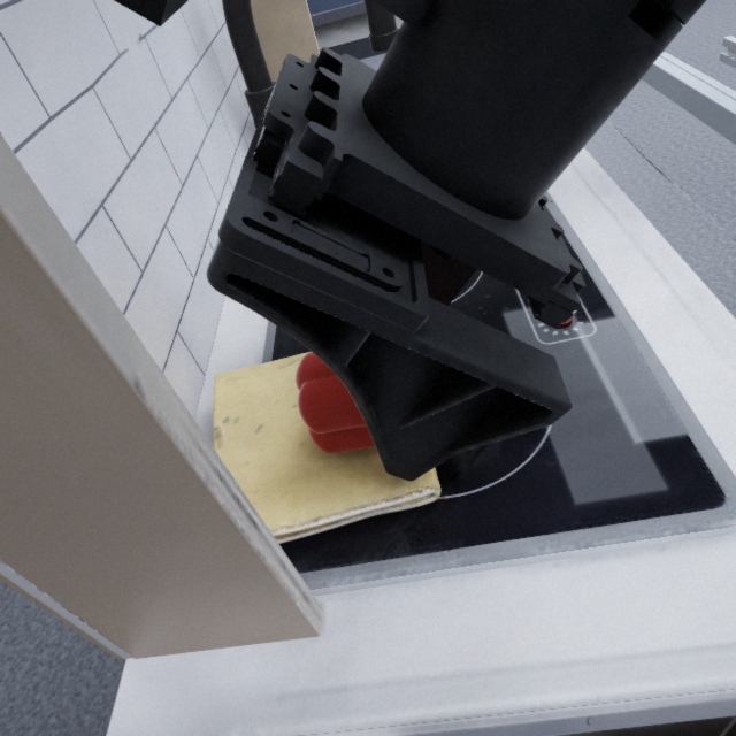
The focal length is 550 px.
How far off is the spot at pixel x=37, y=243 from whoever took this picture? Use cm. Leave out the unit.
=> 8.7
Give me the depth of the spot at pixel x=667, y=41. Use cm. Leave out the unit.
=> 12.1
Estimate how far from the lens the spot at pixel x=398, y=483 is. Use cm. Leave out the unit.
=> 21.9
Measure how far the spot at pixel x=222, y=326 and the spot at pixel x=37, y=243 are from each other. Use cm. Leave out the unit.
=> 27.0
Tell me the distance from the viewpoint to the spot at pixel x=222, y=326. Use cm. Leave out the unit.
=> 35.4
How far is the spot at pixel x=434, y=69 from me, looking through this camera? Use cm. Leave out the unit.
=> 12.4
